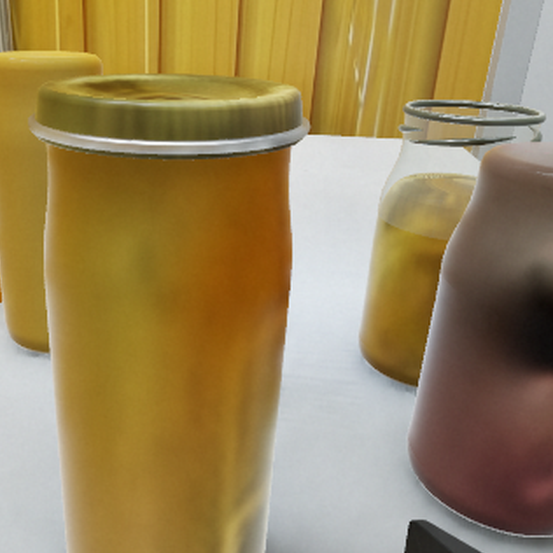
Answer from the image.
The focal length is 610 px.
Depth to the small jar at (552, 361), please. (in centimetres)
=> 19 centimetres
How far back from the lens is the tall jar at (140, 315)? (in centimetres)
=> 11 centimetres
Tell me how far into the scene the point at (405, 349) sits, measured from the camera. (in centimetres)
=> 28 centimetres
How much distance separates the camera from the point at (167, 314)? (in centimetres)
=> 11 centimetres
From this vantage point, how far off is the point at (496, 300)? (in centimetres)
=> 19 centimetres
Distance of the point at (91, 153) from the lens? (in centimetres)
=> 10 centimetres
